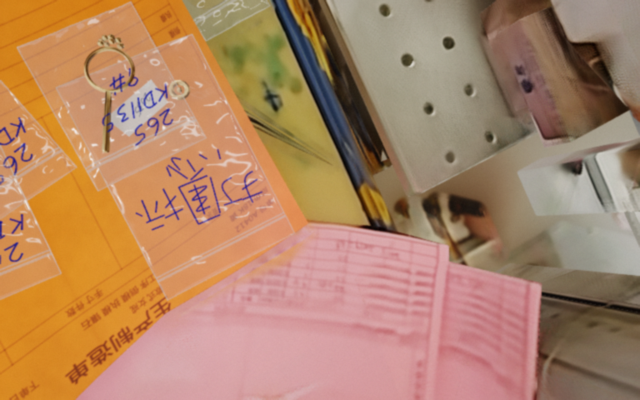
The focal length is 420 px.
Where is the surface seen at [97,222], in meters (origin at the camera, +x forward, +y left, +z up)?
(0.183, 0.096, -0.010)

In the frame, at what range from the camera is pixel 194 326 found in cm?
19.3

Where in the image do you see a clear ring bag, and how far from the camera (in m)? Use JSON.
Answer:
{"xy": [27, 140], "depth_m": 0.174}

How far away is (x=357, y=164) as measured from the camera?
0.218m

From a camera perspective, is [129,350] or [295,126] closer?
[129,350]

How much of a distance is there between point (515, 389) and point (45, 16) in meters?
0.254

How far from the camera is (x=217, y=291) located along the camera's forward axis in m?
0.197

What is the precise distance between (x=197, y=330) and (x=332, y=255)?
0.072m

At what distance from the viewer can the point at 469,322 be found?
19.4 centimetres

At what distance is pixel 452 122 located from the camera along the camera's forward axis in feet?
0.666

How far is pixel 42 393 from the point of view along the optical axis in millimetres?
170

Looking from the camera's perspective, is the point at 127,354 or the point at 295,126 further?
the point at 295,126

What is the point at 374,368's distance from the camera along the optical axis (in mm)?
203

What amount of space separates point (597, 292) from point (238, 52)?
0.721 feet

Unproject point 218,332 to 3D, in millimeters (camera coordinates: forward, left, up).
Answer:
(196, 47, -61)

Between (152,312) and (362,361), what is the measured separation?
0.099m

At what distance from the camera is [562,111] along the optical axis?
0.617 ft

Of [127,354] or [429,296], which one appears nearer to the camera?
[127,354]

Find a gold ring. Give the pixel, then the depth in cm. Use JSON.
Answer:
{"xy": [109, 97], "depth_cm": 17.9}
